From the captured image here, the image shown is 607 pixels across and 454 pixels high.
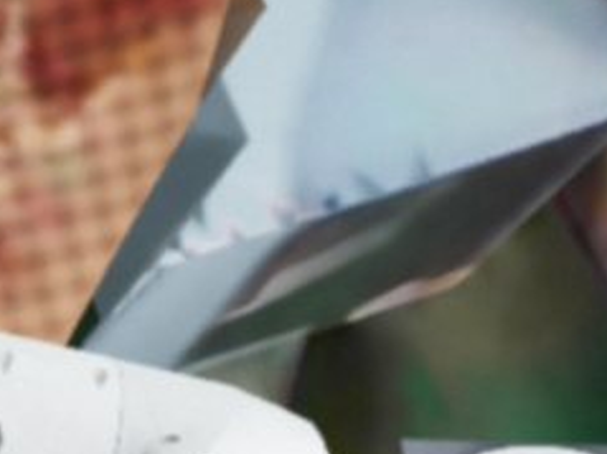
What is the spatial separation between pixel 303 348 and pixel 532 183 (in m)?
0.323

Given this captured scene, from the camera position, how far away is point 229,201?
2.220 m

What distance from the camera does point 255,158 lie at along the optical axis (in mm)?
2250

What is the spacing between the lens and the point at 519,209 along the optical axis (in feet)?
8.451

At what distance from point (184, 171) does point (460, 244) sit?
1.171 feet

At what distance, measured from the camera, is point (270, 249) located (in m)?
2.277

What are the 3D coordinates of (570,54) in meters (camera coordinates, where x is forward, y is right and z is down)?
(2.426, 0.248, -0.160)

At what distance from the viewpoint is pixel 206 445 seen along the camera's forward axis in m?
1.246

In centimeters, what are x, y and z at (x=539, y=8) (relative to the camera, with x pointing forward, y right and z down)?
(244.0, 22.1, -20.4)

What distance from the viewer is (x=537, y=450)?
1.800 metres

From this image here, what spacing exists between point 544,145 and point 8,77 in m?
0.669

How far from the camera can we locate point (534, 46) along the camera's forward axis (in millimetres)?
2415

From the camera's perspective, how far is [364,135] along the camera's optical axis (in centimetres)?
230.0

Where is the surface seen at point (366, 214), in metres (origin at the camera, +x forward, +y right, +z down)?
(2.314, 0.056, -0.011)

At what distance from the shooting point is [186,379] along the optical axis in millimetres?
1306
